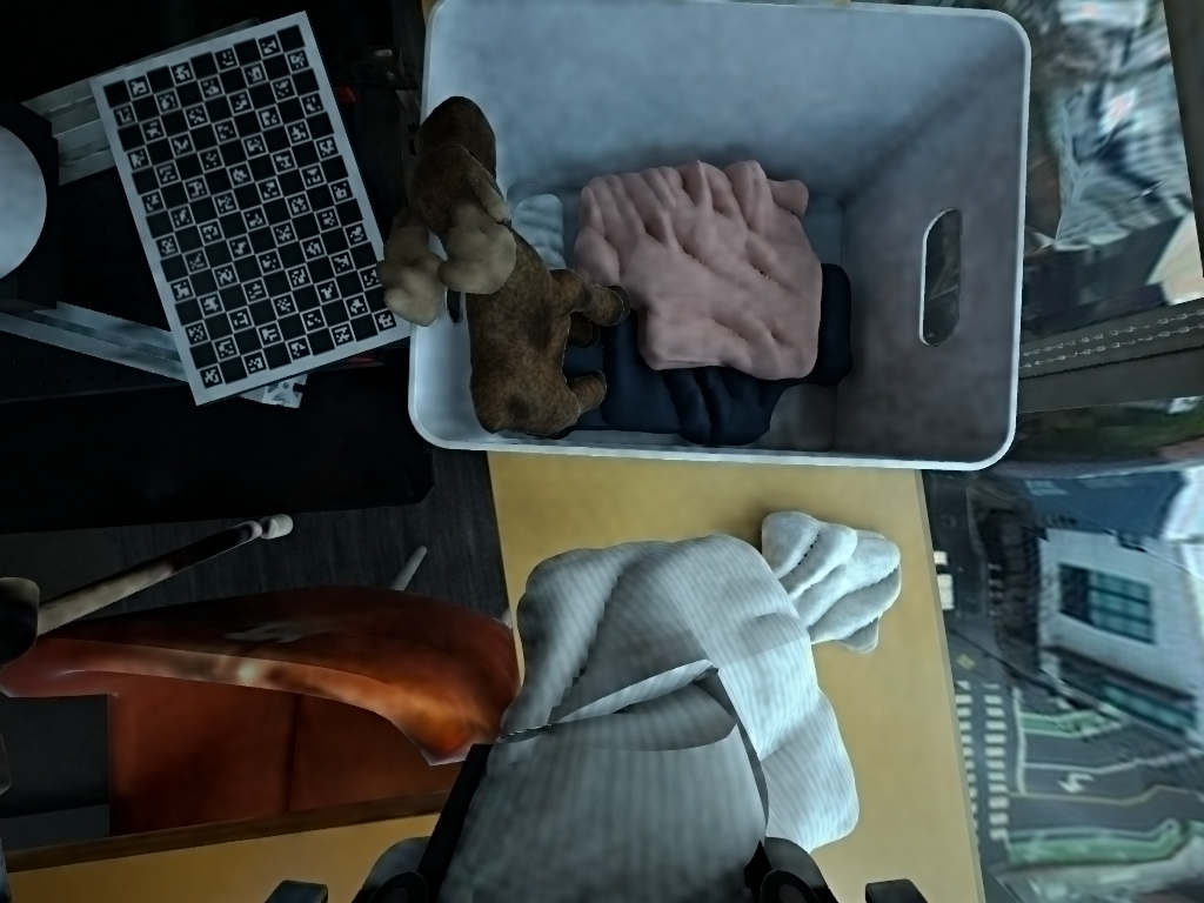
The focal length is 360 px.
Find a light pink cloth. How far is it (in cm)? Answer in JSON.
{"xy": [716, 254], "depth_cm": 31.0}
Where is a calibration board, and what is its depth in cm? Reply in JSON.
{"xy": [235, 108], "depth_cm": 31.6}
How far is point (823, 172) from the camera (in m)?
0.346
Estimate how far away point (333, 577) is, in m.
1.137
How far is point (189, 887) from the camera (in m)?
0.385
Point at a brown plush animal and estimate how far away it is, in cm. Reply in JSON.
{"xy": [459, 153], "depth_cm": 18.3}
